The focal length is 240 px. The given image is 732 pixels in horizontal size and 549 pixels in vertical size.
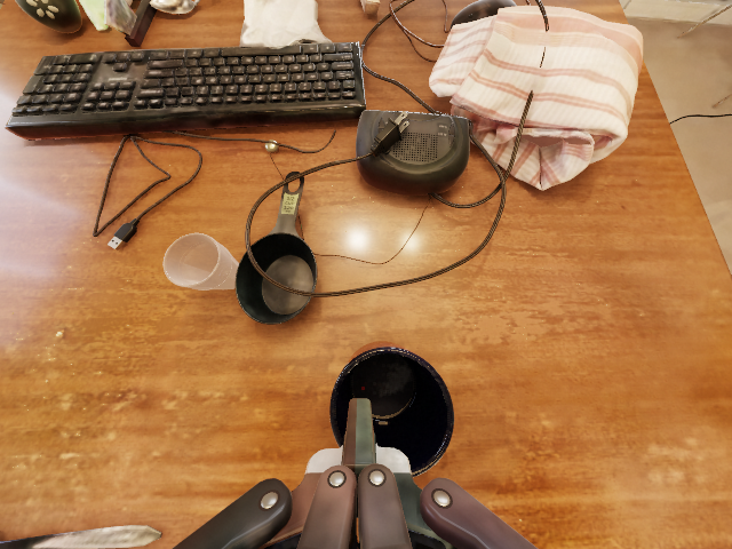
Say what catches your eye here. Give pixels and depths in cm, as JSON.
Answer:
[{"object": "striped cloth", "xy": [579, 116], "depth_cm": 24.7}, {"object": "black keyboard", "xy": [223, 84], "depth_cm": 31.9}, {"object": "black cable", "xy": [388, 132], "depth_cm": 24.9}, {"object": "black rounded speaker", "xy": [432, 168], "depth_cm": 26.5}]

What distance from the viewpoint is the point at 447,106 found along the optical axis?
342 millimetres

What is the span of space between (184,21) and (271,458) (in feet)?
2.039

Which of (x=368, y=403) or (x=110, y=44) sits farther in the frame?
(x=110, y=44)

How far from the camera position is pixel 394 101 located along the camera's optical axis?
13.53 inches

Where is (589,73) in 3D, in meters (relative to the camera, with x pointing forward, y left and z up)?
(0.246, -0.227, 0.204)

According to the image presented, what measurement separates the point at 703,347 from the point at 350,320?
38.7cm

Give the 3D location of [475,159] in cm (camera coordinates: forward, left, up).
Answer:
(32.1, -14.5, 15.2)

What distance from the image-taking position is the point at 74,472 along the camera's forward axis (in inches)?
9.13

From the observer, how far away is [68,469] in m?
0.232

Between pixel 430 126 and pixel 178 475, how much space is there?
43.9 centimetres

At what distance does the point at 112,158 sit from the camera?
0.317m

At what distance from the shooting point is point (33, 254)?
28.4 cm

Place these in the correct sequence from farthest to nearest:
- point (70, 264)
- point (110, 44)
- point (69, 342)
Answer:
1. point (110, 44)
2. point (70, 264)
3. point (69, 342)

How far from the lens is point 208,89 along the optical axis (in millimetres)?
316

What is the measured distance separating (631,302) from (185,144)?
582 mm

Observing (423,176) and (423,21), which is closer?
(423,176)

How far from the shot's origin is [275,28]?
0.348 meters
